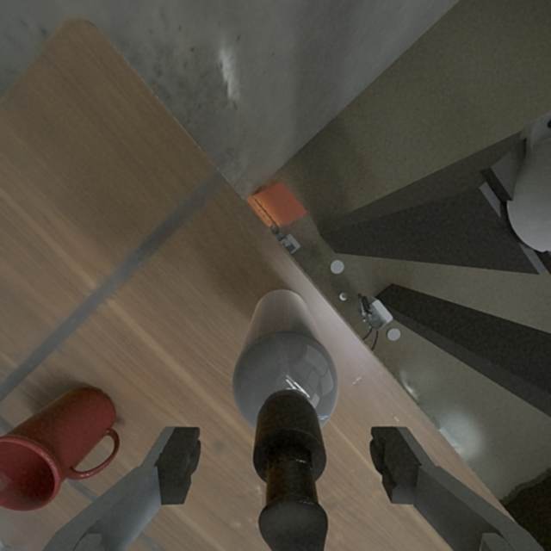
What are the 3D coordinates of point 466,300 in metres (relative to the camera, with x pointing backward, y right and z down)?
(-1.135, 1.139, 0.147)

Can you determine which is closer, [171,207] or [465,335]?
[171,207]

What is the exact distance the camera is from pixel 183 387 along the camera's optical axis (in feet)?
0.881

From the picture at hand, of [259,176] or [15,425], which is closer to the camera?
[15,425]

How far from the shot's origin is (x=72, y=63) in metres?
0.211

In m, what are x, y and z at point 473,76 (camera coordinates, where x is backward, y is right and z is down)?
(-0.963, 1.001, -1.010)

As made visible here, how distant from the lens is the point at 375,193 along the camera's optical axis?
105.1 cm

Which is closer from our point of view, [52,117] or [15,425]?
[52,117]

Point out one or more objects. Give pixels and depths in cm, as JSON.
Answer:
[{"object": "red cup", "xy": [65, 446], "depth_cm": 21.1}]

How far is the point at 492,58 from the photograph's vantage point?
3.119ft

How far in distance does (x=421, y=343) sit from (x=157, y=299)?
146.5 centimetres

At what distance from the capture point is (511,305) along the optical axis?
3.727 ft

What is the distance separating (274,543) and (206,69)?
568 millimetres

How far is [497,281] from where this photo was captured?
1.116m

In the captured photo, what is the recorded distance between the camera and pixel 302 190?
3.458 feet

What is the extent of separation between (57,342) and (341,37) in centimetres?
95.3

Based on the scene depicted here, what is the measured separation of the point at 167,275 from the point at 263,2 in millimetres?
497

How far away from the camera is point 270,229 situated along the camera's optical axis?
1087 mm
